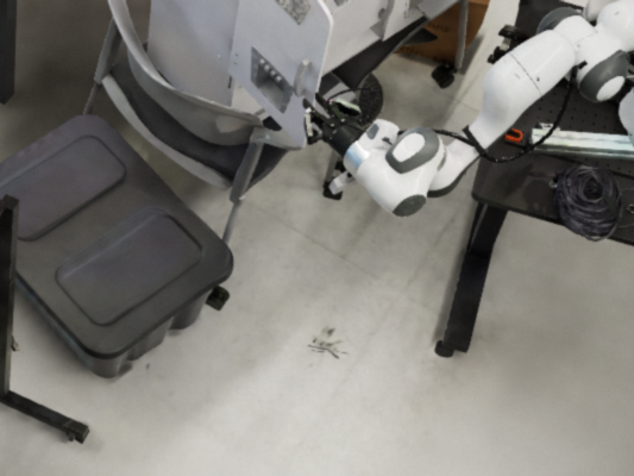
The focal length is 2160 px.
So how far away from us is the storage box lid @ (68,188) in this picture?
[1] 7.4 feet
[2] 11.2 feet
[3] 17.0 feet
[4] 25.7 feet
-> [3]
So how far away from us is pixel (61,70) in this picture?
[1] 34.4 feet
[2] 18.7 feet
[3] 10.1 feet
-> [2]
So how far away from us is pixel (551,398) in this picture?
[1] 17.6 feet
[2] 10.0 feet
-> [1]
